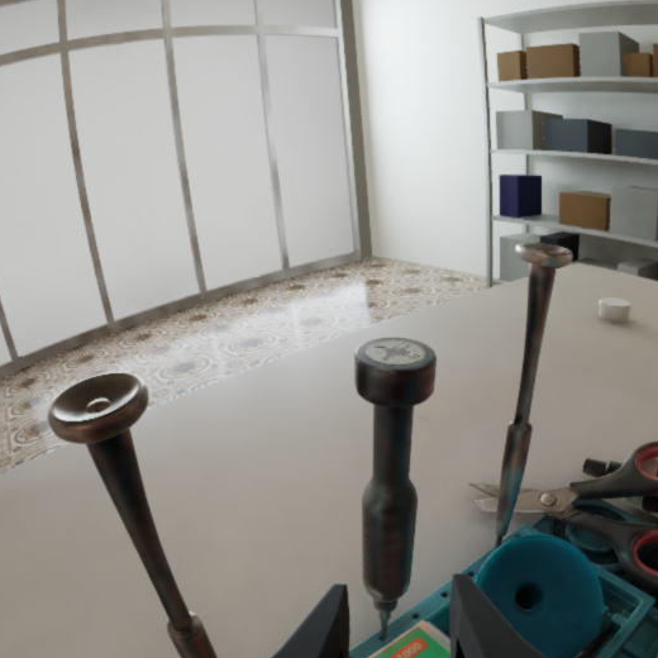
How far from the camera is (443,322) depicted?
19.12 inches

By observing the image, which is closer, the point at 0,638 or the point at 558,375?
the point at 0,638

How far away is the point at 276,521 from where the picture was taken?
23.5 centimetres

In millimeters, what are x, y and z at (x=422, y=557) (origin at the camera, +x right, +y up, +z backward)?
(40, -98, -200)

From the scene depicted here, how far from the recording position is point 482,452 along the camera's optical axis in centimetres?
27.0

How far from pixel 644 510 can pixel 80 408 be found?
0.235 meters

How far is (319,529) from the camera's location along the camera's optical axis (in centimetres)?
22.6

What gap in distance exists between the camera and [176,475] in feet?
0.938

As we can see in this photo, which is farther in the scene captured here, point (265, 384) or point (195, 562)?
point (265, 384)

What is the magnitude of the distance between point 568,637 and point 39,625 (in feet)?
0.745

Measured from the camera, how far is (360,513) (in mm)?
234

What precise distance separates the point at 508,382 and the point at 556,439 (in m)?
0.081

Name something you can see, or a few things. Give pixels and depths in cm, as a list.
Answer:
- slim screwdriver (90,414): 7.3 cm

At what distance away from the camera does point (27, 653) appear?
0.534ft

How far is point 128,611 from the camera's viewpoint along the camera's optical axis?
7.31 inches

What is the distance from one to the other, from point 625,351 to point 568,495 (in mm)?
243

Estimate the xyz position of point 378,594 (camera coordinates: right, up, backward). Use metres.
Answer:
(0.014, -0.076, -0.131)

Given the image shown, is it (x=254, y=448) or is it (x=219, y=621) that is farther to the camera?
(x=254, y=448)
